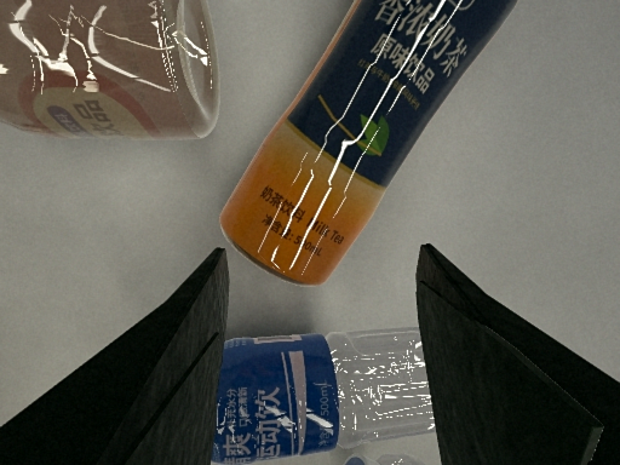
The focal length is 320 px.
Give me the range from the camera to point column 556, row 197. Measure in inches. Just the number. 9.3
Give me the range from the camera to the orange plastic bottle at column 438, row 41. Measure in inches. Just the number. 4.9
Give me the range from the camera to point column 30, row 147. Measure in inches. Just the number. 6.4
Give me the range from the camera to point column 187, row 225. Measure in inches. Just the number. 7.4
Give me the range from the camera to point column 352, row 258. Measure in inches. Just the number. 8.6
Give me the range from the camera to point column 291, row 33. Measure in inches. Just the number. 6.7
